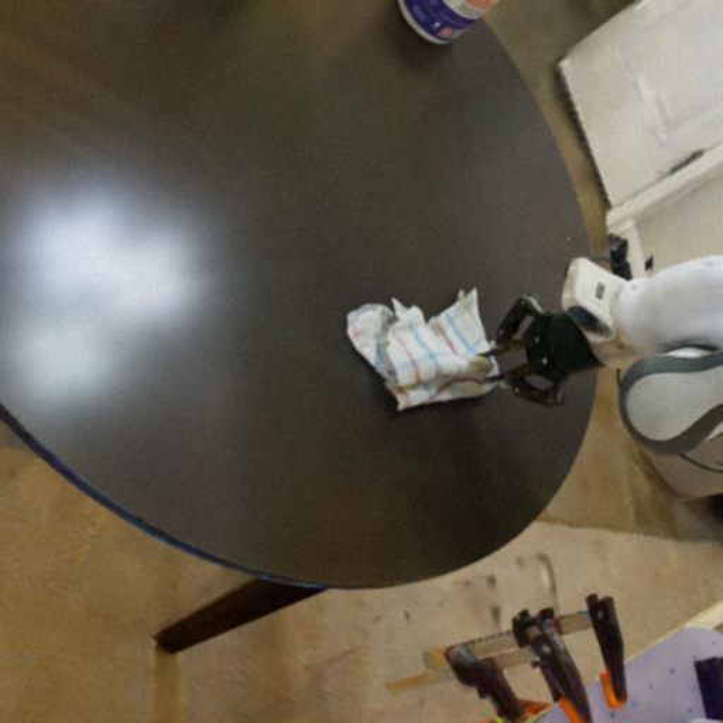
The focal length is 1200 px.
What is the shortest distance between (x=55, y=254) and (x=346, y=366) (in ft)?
1.169

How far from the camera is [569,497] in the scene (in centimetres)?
268.4

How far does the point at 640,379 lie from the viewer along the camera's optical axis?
1.171m

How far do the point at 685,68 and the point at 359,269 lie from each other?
1901 millimetres

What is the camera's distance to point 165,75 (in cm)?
136.3

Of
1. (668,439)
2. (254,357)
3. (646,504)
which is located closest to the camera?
(668,439)

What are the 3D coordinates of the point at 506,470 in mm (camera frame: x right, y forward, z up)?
(176, 1462, -133)

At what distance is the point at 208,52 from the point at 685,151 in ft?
6.272

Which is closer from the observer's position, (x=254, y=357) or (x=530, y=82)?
(x=254, y=357)

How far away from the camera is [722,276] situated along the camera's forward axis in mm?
1192

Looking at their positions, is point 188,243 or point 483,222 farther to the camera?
point 483,222

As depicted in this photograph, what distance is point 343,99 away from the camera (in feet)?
5.060

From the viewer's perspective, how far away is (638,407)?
1.168 m

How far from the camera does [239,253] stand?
1.328 metres

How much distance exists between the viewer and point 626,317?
1.257 meters

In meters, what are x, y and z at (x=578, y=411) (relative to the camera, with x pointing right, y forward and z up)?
(0.288, 1.594, -0.067)

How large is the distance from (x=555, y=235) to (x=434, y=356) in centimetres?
41.6
